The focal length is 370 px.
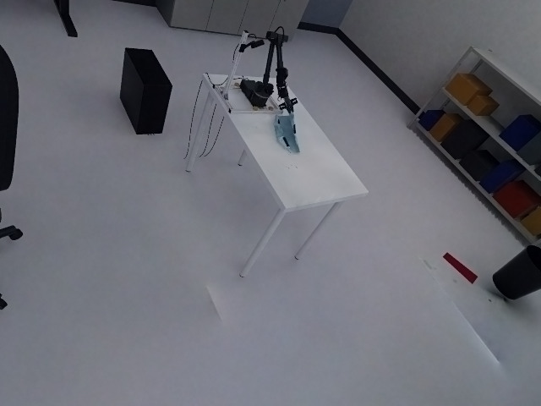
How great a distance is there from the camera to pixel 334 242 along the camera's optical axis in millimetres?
2677

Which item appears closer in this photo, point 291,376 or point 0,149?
point 0,149

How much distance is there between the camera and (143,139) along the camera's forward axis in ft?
8.616

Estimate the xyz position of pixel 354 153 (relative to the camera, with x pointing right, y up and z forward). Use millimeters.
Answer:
(814, 479, 3579)

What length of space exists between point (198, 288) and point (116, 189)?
80.8 centimetres

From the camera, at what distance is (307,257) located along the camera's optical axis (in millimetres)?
2484

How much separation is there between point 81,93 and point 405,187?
2.864 meters

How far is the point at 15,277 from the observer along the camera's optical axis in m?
1.726

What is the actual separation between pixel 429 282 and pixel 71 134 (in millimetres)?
2729

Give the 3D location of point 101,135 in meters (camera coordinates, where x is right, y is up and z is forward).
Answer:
(-1.144, 0.454, 2.496)

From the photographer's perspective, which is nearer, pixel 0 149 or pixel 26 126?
pixel 0 149

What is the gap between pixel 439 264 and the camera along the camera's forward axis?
296.6 centimetres

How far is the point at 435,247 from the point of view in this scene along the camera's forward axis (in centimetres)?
309.4

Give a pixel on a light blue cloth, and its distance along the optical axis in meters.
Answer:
(280, 125), 2.033 meters

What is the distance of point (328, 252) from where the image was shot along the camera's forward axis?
2.589m

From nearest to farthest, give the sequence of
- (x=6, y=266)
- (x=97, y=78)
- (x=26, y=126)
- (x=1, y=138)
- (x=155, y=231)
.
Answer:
(x=1, y=138), (x=6, y=266), (x=155, y=231), (x=26, y=126), (x=97, y=78)

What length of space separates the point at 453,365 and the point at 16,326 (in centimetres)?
244.0

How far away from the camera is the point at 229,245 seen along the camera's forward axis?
230.6 cm
